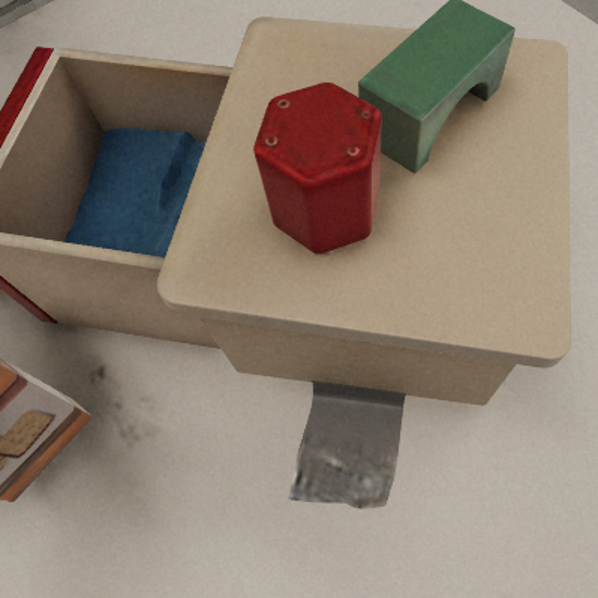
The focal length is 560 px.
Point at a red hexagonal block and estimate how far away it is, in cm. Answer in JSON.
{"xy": [303, 189], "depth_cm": 17.1}
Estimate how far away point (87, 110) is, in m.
0.30
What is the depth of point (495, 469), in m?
0.28
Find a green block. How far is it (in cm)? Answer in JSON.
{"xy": [438, 78], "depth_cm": 20.0}
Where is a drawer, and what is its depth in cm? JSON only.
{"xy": [17, 194], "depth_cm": 26.1}
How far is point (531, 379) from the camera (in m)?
0.29
